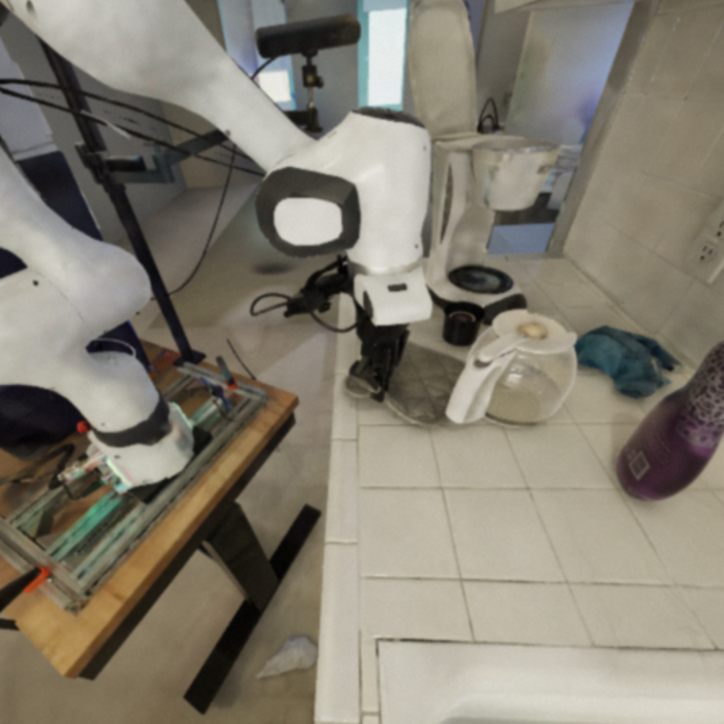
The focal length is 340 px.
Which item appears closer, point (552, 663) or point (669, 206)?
point (552, 663)

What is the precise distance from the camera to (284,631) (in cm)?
103.4

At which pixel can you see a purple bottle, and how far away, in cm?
(698, 433), 36.9 cm

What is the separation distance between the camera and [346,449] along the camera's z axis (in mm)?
506

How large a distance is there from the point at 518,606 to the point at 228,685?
1077 mm

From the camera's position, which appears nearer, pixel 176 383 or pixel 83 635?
pixel 83 635

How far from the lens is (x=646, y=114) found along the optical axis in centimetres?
77.5

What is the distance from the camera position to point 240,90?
1.238 feet

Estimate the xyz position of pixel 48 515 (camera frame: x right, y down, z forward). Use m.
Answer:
(-0.585, 0.288, 0.563)

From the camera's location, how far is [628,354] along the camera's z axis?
630 mm

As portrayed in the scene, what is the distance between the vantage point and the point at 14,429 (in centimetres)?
60.9

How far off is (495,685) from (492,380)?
0.334m

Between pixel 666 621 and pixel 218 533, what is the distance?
713mm

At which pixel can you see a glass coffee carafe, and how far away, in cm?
(499,384), 49.0 cm

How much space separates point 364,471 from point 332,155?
37.8 centimetres

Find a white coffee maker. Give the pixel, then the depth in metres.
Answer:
[509,183], 0.634 metres

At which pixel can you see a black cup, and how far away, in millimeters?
(465, 332), 677 millimeters

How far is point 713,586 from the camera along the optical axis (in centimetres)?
37.7

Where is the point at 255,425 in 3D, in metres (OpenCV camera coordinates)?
(-0.251, 0.151, 0.760)

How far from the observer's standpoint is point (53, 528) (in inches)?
22.13

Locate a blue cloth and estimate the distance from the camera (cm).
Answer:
(633, 362), 61.6 cm
